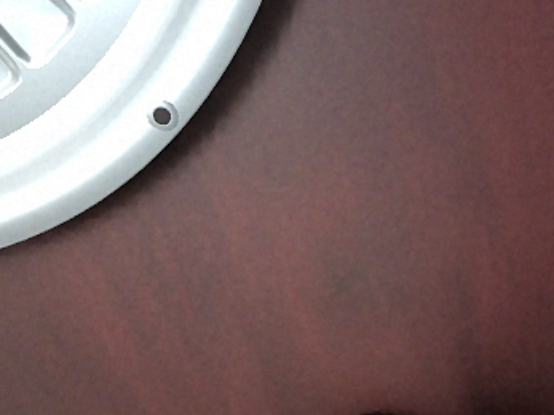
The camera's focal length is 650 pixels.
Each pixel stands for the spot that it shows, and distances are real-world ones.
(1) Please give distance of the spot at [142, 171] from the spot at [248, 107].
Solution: 25 millimetres
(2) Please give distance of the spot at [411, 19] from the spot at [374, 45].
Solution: 8 millimetres
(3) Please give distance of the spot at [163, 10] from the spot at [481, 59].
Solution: 57 millimetres
